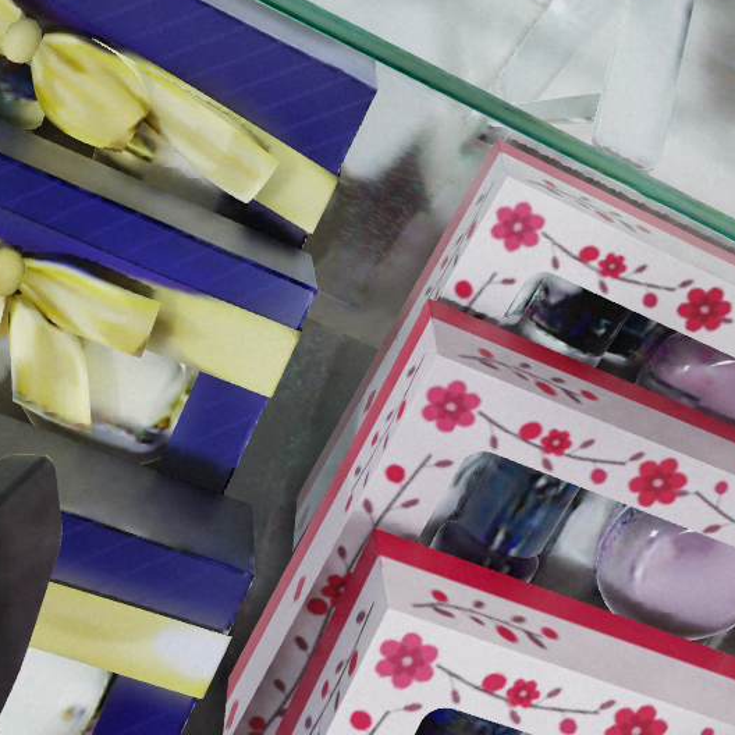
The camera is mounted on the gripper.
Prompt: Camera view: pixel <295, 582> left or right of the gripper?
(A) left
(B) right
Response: A

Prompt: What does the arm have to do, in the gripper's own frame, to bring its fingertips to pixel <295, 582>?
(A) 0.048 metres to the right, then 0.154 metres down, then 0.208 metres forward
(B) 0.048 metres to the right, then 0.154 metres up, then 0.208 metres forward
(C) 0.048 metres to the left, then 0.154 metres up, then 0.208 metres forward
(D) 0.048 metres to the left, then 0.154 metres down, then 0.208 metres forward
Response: D

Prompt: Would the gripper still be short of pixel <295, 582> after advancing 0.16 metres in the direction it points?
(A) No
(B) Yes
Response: B

